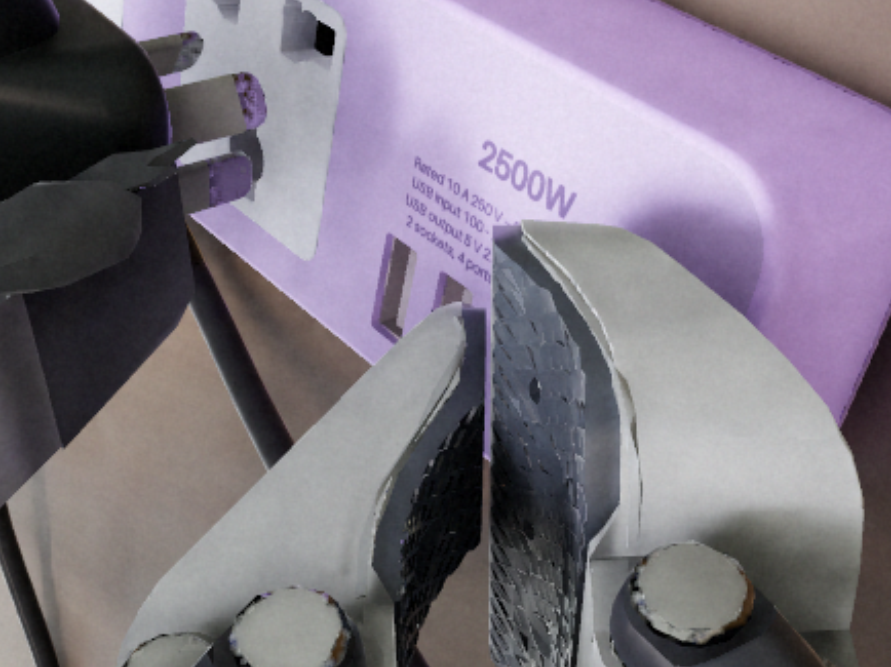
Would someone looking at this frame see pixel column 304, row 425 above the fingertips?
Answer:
no
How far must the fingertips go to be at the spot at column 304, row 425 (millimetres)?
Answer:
105
